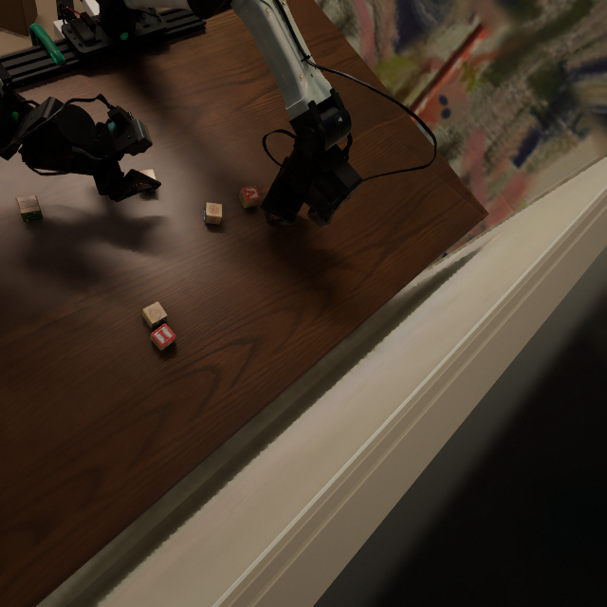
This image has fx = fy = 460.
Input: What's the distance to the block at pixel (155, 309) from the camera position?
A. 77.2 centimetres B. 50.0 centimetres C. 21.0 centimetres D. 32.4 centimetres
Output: A
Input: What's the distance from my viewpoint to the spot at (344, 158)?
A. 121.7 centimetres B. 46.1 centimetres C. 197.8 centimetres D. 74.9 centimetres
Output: D
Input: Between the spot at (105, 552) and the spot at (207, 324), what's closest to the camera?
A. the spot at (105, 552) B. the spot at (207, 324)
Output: B
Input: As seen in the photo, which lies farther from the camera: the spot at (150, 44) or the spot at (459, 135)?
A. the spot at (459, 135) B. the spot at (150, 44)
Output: A
